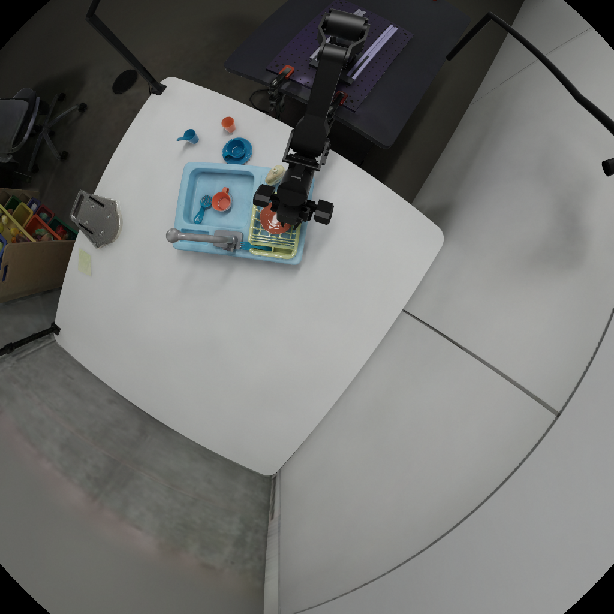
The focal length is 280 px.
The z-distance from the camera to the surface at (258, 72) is 61 cm.
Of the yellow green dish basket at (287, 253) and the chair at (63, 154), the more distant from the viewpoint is the chair.
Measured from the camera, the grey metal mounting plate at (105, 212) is 76 cm away.
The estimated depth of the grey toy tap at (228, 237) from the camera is 64 cm.
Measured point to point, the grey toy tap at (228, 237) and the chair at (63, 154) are 185 cm apart.
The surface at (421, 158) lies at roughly 140 cm from the camera.
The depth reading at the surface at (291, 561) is 55 cm.
